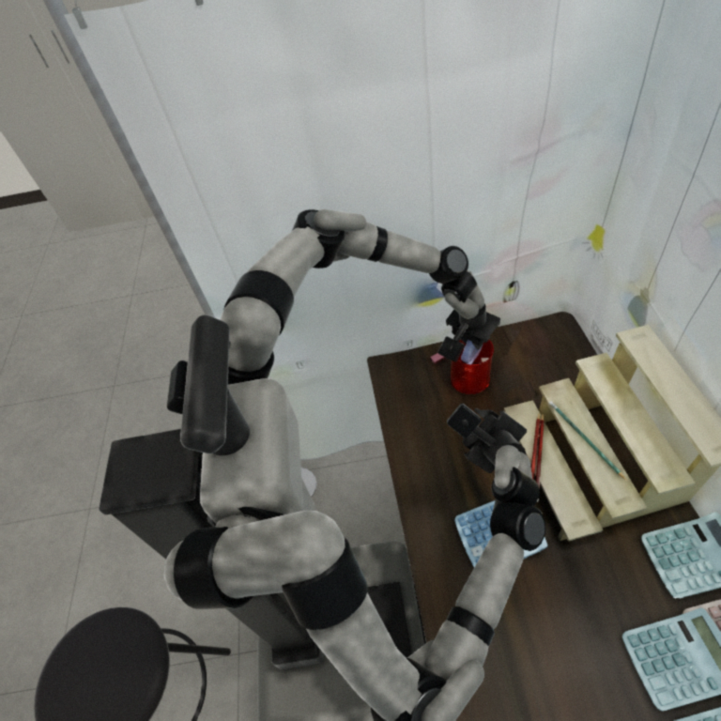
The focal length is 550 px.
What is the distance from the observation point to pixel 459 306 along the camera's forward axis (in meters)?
1.113

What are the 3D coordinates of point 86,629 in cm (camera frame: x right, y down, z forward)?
(-69.3, 68.1, 138.2)

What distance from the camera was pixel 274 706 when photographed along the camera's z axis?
145.2 cm

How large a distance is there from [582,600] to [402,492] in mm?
403

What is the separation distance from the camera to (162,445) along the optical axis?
77.0 centimetres

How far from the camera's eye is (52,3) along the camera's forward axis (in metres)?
0.789

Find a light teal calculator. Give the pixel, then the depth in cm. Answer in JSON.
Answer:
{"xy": [678, 659], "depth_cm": 93.0}

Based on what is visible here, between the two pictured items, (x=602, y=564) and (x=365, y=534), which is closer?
(x=602, y=564)

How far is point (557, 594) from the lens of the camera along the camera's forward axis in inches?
40.65

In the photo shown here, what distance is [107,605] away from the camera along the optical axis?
1877 millimetres

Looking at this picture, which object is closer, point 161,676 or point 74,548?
point 161,676

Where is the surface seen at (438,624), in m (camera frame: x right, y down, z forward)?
(0.148, 0.498, 1.027)

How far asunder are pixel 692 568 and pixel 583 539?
19.0cm

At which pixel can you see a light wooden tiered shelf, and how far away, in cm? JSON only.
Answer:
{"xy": [686, 403], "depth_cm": 98.1}

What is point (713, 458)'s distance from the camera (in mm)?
913

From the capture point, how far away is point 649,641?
0.955 meters

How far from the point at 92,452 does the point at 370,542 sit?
1.242m

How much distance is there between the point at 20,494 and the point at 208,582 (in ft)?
6.575

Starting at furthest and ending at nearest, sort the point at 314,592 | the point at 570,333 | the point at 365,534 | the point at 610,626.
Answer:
the point at 365,534 → the point at 570,333 → the point at 610,626 → the point at 314,592
